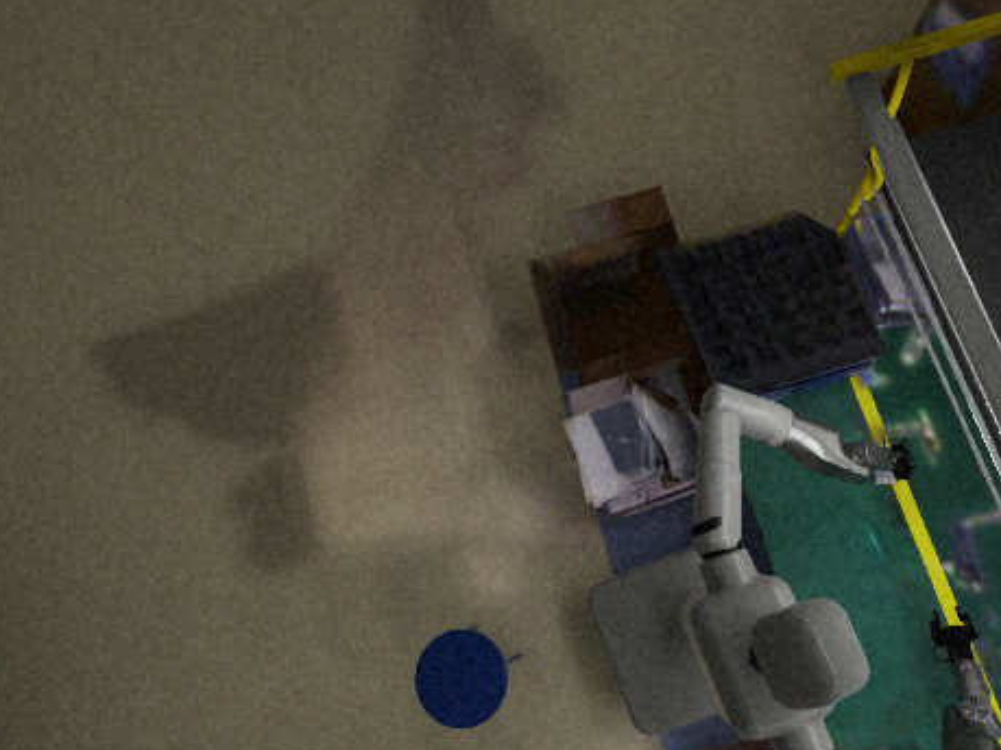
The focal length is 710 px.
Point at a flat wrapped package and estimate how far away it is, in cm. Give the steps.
Position in the image: (600, 439)
Edges: (600, 405), (627, 488)
Span in pixels = √((627 - 600)² + (488 - 405)²) = 87 px
Real span ≈ 26.0 cm
Depth = focal length × real span / span in pixels = 710 × 26.0 / 87 = 212.2 cm
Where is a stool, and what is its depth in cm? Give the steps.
Position in the image: (454, 692)
Edges: (435, 719), (488, 637)
Span in pixels = √((488 - 435)² + (719 - 637)²) = 98 px
Real span ≈ 27.9 cm
Depth = focal length × real span / span in pixels = 710 × 27.9 / 98 = 202.1 cm
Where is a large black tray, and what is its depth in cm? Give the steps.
Position in the image: (784, 330)
Edges: (682, 328), (856, 278)
Span in pixels = √((856 - 682)² + (328 - 278)²) = 181 px
Real span ≈ 46.8 cm
Depth = focal length × real span / span in pixels = 710 × 46.8 / 181 = 183.6 cm
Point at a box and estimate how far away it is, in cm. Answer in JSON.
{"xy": [626, 504], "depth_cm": 231.3}
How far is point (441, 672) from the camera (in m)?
2.114
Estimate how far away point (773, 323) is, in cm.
185.2
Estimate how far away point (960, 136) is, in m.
1.591
